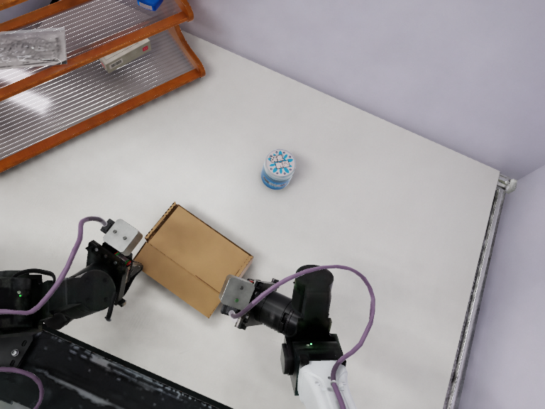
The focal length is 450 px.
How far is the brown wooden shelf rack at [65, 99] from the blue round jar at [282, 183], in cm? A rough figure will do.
49

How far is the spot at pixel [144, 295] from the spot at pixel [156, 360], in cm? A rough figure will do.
12

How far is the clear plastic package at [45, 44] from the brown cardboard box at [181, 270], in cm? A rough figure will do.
48

